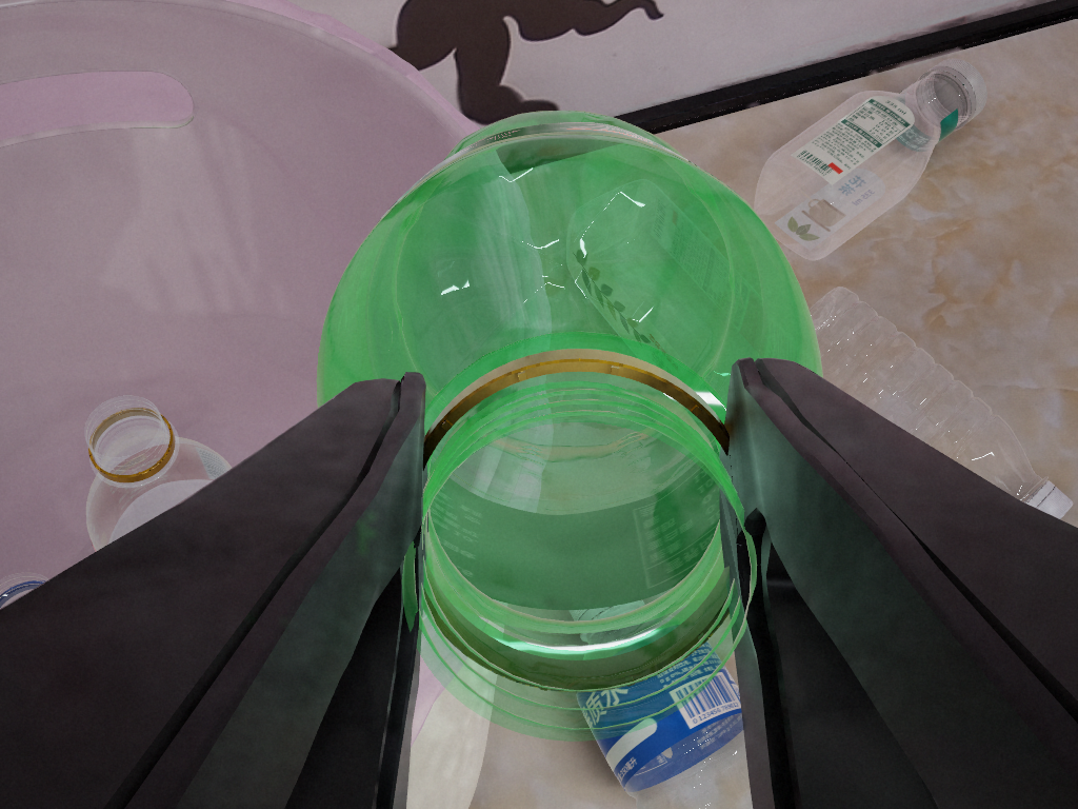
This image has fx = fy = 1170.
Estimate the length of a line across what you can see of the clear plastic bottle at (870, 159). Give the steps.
Real size ~ 7.0 cm
Endpoints: (833, 109), (901, 200)
Size in the image = sqrt((901 - 833)**2 + (200 - 109)**2) = 114 px
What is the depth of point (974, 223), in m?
0.706
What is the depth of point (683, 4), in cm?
74.5
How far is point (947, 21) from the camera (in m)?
0.866
